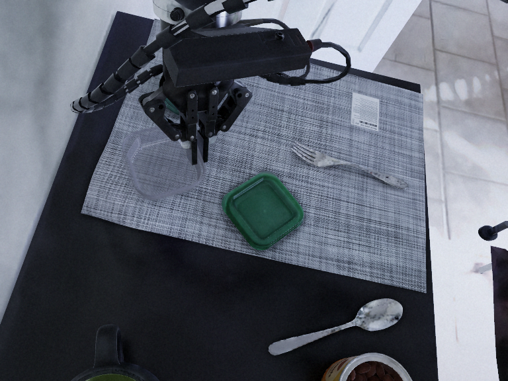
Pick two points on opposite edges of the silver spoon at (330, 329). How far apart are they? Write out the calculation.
Actual size ≈ 17.6 cm
Endpoints: (267, 351), (402, 306)
Size in the image = √((402 − 267)² + (351 − 306)²) = 142 px
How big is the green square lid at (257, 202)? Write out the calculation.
Actual size ≈ 8.9 cm
Endpoints: (242, 183), (284, 237)
Size in the image = √((284 − 242)² + (237 − 183)²) = 68 px
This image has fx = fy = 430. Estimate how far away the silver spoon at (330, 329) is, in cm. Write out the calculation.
Depth = focal length × actual size / size in the image = 430 × 17.6 / 142 = 53.3 cm
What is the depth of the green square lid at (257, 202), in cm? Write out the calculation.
Depth = focal length × actual size / size in the image = 430 × 8.9 / 68 = 56.3 cm
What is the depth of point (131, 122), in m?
0.581
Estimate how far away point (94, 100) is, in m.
0.322
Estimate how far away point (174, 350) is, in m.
0.476
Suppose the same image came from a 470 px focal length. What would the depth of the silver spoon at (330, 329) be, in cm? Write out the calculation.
Depth = focal length × actual size / size in the image = 470 × 17.6 / 142 = 58.3 cm
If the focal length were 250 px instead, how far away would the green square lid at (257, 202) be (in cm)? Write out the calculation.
Depth = focal length × actual size / size in the image = 250 × 8.9 / 68 = 32.7 cm
